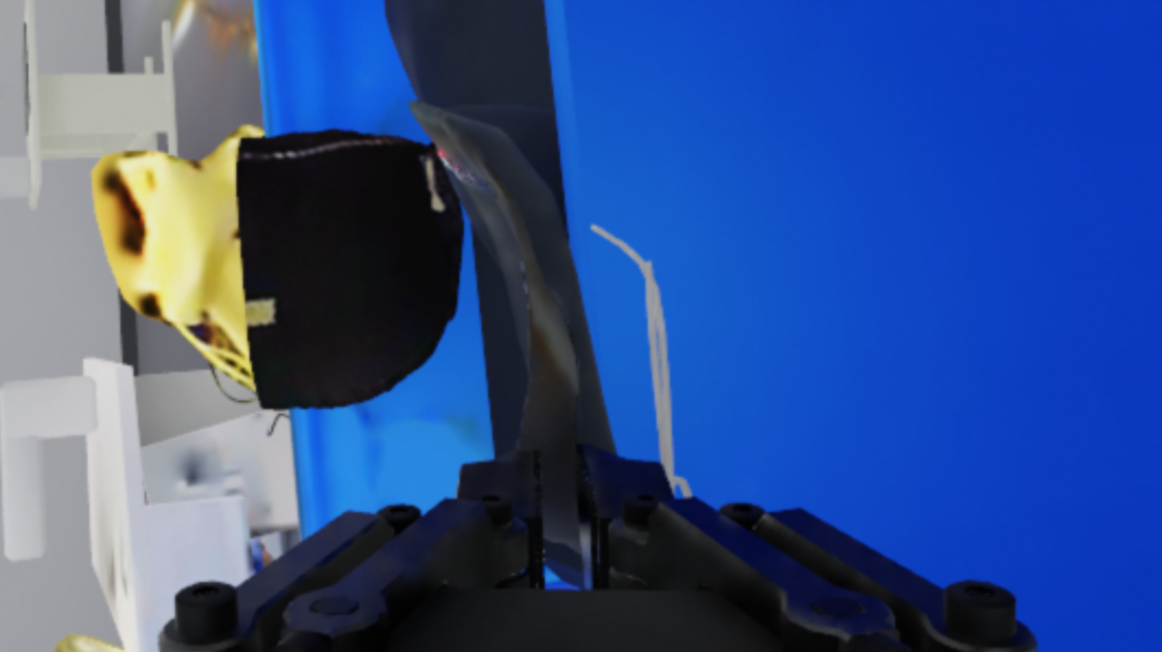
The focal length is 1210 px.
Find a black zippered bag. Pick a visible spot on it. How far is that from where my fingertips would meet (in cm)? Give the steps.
Where the fingertips would meet: pixel (556, 456), depth ≈ 23.7 cm
Black zippered bag: pixel (346, 254), depth ≈ 74.6 cm
Forward = object depth - fingertip depth = 74.6 - 23.7 = 50.9 cm
Right of the fingertips ≈ -7.6 cm
Down from the fingertips ≈ -1.1 cm
Distance = √(forward² + right² + down²) = √(50.9² + (-7.6)² + (-1.1)²) = 51.5 cm
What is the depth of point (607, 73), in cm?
39.4
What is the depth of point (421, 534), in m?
0.148
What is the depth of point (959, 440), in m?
0.417
